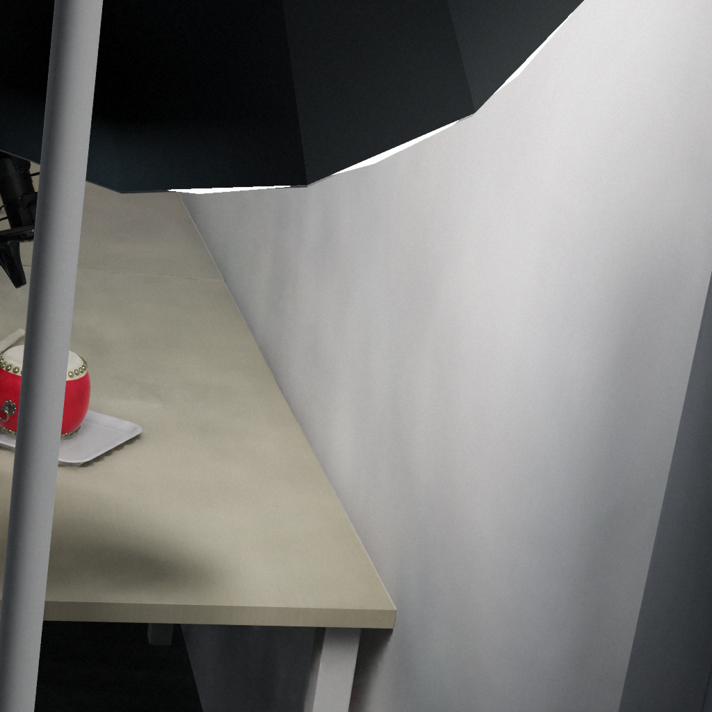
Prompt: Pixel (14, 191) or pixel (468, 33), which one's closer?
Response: Of the two, pixel (468, 33) and pixel (14, 191), the one nearest the camera is pixel (468, 33).

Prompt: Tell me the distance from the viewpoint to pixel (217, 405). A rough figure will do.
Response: In this image, the depth of pixel (217, 405) is roughly 255 centimeters.

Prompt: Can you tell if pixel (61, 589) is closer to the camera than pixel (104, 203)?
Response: Yes.

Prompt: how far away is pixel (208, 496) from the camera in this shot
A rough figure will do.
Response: Relative to the camera, pixel (208, 496) sits at a depth of 220 centimeters.

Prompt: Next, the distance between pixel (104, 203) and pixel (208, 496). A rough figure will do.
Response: distance from pixel (104, 203) to pixel (208, 496) is roughly 165 centimeters

